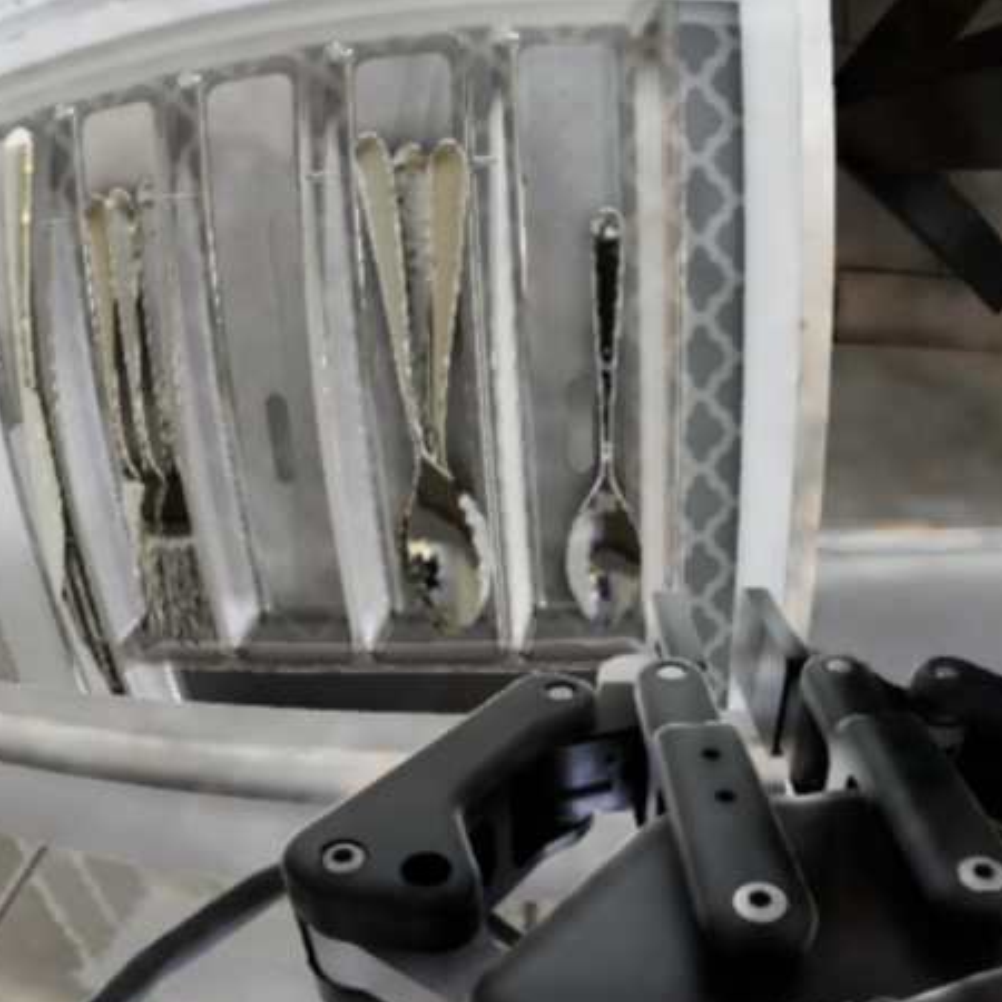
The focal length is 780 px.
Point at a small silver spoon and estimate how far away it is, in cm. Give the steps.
Location: (600, 582)
Opposite edges: (604, 209), (604, 627)
Apparent span = 627 - 209 = 418 px
Real span: about 17.5 cm
Depth = focal length * real span / apparent span = 780 * 17.5 / 418 = 32.7 cm
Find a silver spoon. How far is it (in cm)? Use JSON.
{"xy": [441, 517], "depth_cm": 31.6}
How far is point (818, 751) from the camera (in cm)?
12.5
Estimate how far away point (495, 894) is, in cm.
10.4
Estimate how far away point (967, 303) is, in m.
0.978
